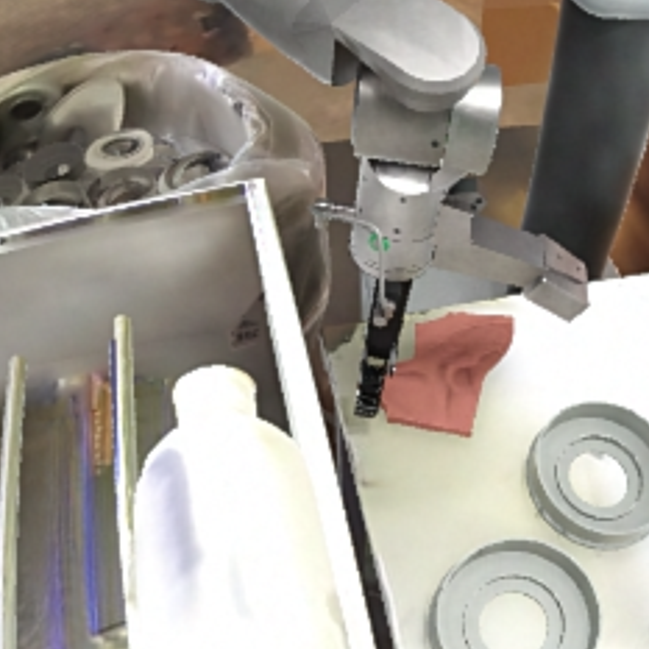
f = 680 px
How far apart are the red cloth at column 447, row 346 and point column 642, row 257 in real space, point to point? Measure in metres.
0.867

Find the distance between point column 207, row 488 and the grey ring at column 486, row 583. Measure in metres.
0.234

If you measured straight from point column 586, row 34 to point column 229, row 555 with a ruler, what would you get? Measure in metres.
0.590

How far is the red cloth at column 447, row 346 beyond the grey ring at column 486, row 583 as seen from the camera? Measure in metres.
0.150

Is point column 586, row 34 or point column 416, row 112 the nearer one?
point column 416, row 112

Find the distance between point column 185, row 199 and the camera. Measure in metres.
0.615

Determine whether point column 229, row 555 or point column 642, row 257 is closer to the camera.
point column 229, row 555

